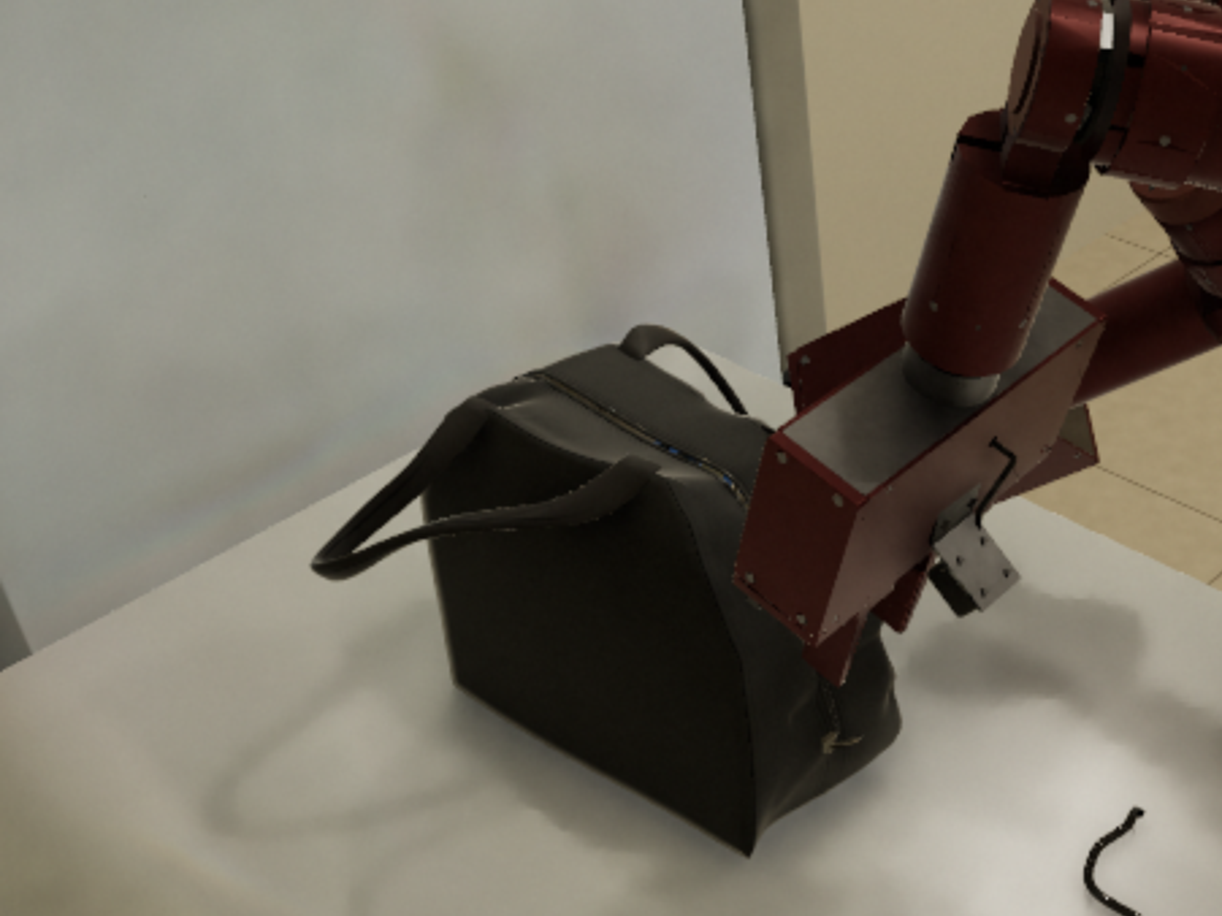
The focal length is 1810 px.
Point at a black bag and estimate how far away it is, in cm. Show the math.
Location: (575, 573)
Edge pixels: (452, 409), (846, 780)
Apparent size = sqrt((846 - 452)^2 + (780 - 409)^2) = 541 px
Physical size ≈ 26.3 cm
Distance = focal length * physical size / apparent size = 1810 * 26.3 / 541 = 88.0 cm
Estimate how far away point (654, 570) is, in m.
0.811
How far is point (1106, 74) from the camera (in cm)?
56.5
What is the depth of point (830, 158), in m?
2.651
